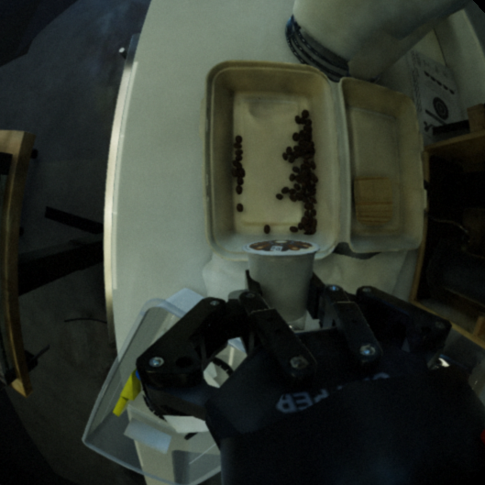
Operator: left or right of the gripper, the beige container at (344, 137)?
Robot: right
Operator: Distance, please: fingertips to the wooden plaque at (369, 197). (Unit: centimetres) Number only.
Robot: 20.5
Operator: Quick check: fingertips to the beige container at (344, 137), along the approach axis, how far in centimetres? Number only.
Robot: 10.9
Operator: Do the fingers need to come up or go down in the wrist cam's view to aim at the beige container at (344, 137)?
Robot: up
